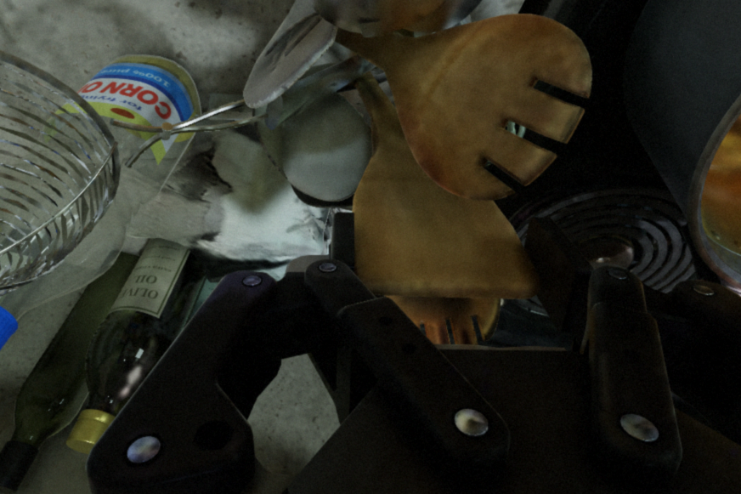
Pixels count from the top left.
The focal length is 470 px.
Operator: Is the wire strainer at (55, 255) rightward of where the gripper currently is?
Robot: nope
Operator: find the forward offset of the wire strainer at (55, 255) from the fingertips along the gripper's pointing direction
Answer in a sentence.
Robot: Along where the gripper points, the separation between its tips and the wire strainer at (55, 255) is 27mm.
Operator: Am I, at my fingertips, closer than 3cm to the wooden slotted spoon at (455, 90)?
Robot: nope
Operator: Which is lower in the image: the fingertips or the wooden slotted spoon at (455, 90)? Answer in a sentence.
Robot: The fingertips are lower in the image.
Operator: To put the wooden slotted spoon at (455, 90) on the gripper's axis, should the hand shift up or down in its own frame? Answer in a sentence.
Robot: In the end effector's frame, pointing straight at the wooden slotted spoon at (455, 90) requires the gripper to move up.
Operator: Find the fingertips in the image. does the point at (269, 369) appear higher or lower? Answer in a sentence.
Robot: The point at (269, 369) is lower in the image.
